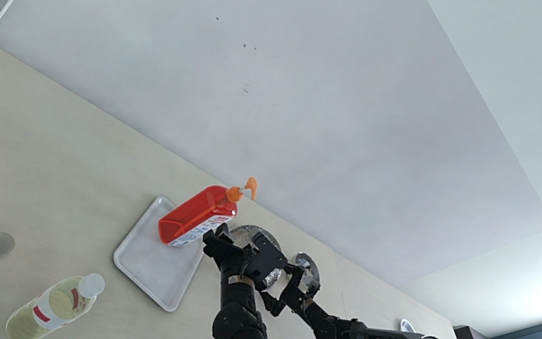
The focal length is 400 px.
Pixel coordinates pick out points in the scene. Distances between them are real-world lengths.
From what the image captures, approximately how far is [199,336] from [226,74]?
0.64 m

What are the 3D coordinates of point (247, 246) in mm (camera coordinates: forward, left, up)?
(815, 47, -155)

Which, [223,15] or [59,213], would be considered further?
[223,15]

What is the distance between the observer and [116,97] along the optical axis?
103.7cm

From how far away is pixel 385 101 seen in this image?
112.9cm

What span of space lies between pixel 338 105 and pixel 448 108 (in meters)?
0.33

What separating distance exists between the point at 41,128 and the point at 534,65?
1241mm

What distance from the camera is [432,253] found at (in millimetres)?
1857

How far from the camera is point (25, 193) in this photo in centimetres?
78.7

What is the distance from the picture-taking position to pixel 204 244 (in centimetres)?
109.9

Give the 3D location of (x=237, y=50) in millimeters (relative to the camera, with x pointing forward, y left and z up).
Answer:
(963, 80, 286)

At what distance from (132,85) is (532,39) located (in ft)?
3.33

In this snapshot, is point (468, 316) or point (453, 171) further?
point (468, 316)

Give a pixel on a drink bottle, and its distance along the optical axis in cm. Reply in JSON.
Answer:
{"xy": [80, 298], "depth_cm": 57.2}

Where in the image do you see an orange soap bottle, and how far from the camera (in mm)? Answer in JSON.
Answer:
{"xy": [187, 220], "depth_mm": 943}

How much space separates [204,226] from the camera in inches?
37.63

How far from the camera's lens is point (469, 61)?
104.8cm

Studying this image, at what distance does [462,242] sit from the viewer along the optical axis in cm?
180.1

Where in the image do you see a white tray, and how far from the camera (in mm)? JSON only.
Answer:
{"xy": [141, 259], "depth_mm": 923}
